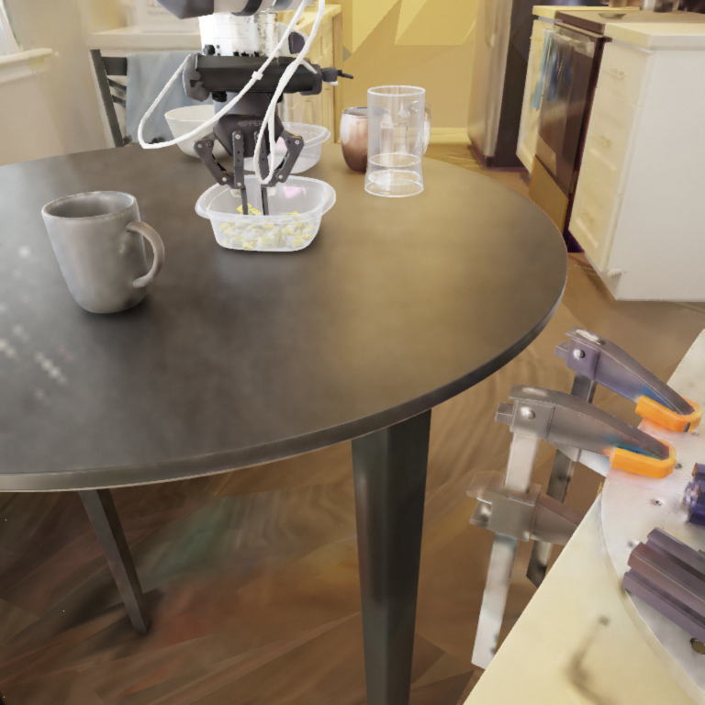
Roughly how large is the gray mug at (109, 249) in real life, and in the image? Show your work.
Actual span ≈ 13.0 cm
Opposite edges: (89, 192), (130, 307)
Span in pixels = sqrt((130 - 89)^2 + (307 - 192)^2) = 122 px
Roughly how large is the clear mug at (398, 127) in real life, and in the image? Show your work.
Actual span ≈ 17.8 cm
Opposite edges: (396, 197), (400, 85)
Span in pixels = sqrt((400 - 396)^2 + (197 - 85)^2) = 112 px
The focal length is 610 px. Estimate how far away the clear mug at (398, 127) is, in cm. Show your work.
Depth = focal length * actual span / span in pixels = 610 * 17.8 / 112 = 96.9 cm
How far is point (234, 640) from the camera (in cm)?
112.3
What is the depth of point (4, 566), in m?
1.26
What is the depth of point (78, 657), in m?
1.09
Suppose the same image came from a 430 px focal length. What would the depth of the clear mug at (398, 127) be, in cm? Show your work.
Depth = focal length * actual span / span in pixels = 430 * 17.8 / 112 = 68.3 cm
